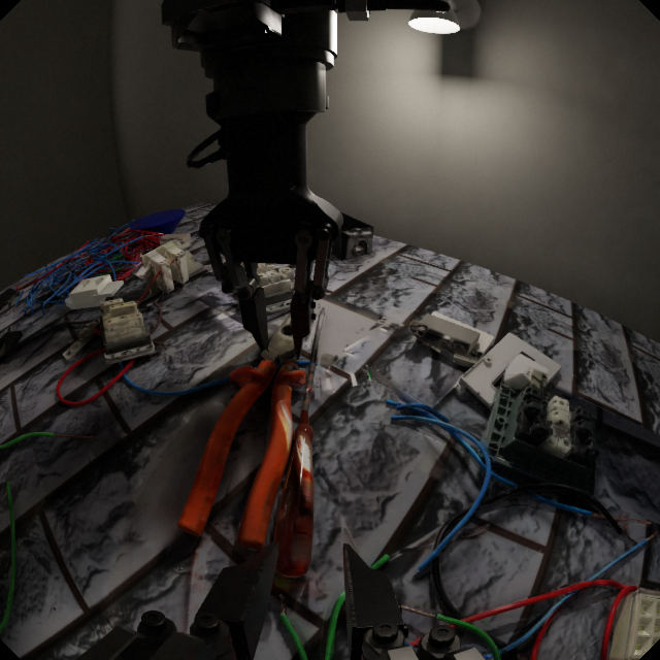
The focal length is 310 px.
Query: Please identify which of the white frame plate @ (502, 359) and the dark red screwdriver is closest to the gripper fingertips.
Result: the dark red screwdriver
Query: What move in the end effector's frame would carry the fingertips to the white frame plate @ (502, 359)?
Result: right 16.3 cm, up 8.5 cm and forward 12.8 cm
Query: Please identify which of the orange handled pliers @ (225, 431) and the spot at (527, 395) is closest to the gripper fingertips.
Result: the orange handled pliers @ (225, 431)
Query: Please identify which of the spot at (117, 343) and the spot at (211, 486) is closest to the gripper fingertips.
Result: the spot at (211, 486)
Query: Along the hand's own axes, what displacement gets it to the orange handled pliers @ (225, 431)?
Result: left 5.9 cm, up 3.8 cm and forward 7.0 cm
